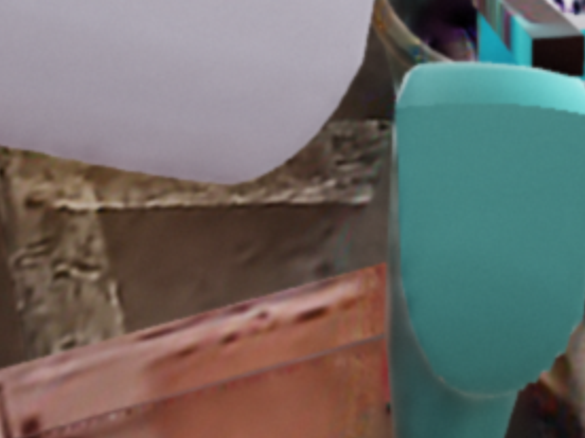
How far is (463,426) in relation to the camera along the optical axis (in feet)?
1.72

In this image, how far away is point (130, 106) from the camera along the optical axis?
1.166ft

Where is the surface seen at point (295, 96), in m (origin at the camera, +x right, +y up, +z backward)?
(0.001, 0.042, -0.377)

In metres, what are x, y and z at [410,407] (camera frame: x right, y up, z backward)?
(0.058, -0.094, -0.543)

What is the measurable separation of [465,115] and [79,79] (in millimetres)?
146

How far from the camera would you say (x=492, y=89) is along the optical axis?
41.4 cm

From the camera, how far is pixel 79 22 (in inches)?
13.19

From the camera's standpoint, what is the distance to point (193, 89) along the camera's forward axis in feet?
1.18

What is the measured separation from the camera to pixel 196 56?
13.99 inches

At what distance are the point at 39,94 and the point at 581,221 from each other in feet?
0.72

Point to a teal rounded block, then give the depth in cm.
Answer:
(482, 322), 43.0 cm

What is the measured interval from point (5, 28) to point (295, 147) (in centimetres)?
11.0

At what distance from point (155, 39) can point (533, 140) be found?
0.16 metres

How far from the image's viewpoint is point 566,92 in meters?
0.43

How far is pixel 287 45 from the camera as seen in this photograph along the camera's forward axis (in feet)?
1.21
